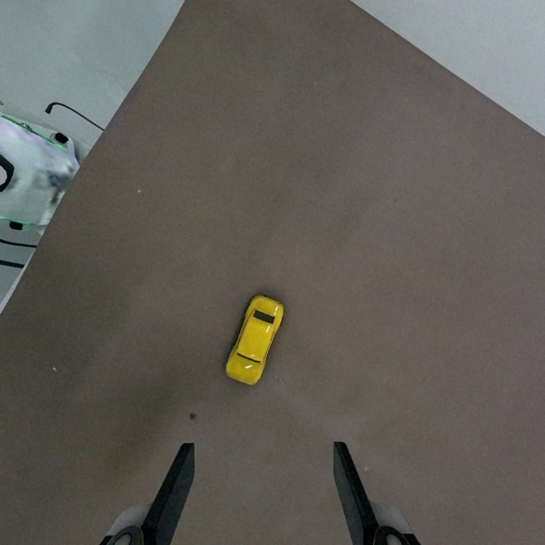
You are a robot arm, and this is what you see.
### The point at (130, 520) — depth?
79 millimeters.

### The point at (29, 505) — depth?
274 millimeters.

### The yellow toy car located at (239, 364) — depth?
237 millimeters.

